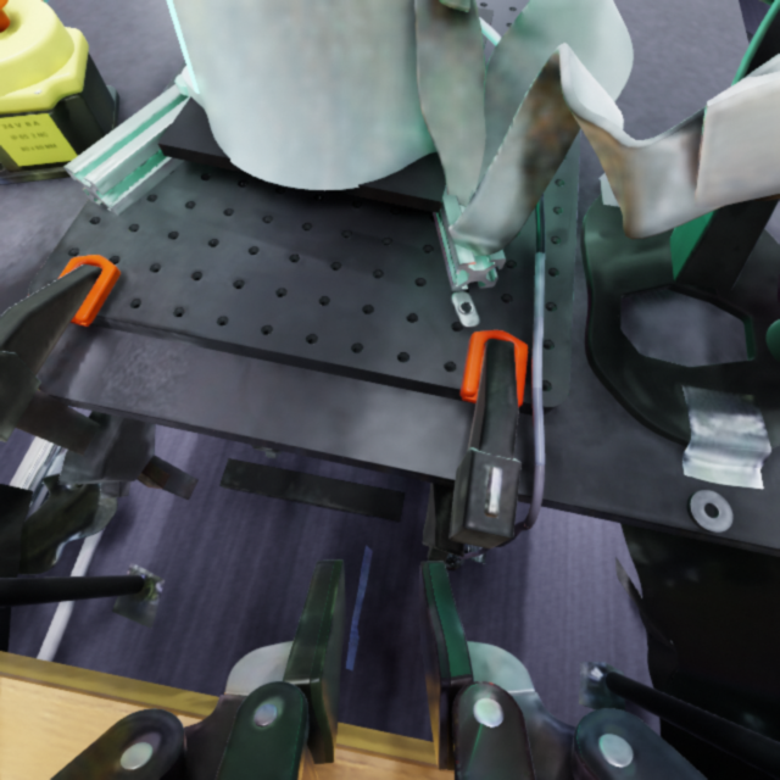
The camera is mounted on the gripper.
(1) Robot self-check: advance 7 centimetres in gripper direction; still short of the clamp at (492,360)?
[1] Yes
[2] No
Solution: [1]
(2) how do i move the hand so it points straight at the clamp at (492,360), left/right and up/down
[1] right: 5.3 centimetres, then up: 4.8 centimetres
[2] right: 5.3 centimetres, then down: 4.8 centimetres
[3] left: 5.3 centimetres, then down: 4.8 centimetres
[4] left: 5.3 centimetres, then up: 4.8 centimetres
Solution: [1]
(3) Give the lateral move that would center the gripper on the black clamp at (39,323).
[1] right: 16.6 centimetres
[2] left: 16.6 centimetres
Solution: [2]
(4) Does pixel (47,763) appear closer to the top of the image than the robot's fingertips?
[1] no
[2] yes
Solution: [1]
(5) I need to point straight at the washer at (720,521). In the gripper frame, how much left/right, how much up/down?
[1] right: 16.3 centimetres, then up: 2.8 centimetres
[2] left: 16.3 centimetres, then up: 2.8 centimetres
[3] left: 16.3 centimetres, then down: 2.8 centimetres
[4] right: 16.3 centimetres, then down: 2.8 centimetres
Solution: [4]
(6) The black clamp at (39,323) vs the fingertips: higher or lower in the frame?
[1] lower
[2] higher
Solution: [2]
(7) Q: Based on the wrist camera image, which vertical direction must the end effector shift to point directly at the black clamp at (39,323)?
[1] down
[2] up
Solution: [2]
